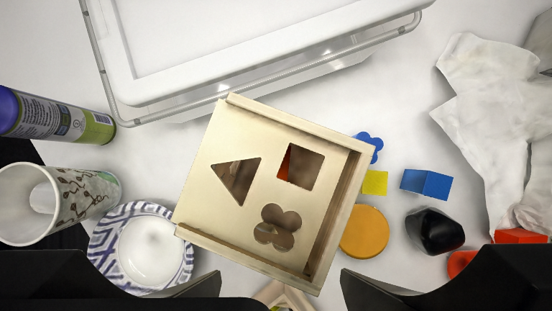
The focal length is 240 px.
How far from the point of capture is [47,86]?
38.0cm

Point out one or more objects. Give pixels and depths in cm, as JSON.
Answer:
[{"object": "blue spray bottle", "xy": [45, 112], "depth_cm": 26.3}, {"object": "wooden shape sorter cube", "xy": [251, 147], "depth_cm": 22.4}, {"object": "blue rectangular block", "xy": [415, 181], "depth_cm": 30.2}, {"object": "white tissue", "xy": [489, 110], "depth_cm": 29.5}, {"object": "black faceted block", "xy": [439, 229], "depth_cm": 28.7}]

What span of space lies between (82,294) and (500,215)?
40.8 centimetres

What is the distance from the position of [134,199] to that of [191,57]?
0.247 meters

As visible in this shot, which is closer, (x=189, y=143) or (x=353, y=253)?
(x=353, y=253)

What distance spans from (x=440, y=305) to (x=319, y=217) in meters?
0.156

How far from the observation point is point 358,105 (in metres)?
0.348

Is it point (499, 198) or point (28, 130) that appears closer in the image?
point (28, 130)

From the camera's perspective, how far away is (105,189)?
330 millimetres

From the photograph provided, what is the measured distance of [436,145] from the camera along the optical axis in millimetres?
339

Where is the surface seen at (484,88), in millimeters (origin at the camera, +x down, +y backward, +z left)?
(-81, -290, -251)

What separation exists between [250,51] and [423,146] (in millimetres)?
273

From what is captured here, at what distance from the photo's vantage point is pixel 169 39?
0.776 ft

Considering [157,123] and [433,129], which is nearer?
[433,129]

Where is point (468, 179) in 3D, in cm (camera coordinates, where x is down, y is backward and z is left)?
(3.4, -33.5, -26.9)

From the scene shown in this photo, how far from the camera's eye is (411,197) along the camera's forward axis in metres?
0.339

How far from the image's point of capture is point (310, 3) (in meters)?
0.231

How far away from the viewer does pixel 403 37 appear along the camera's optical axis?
0.346 m
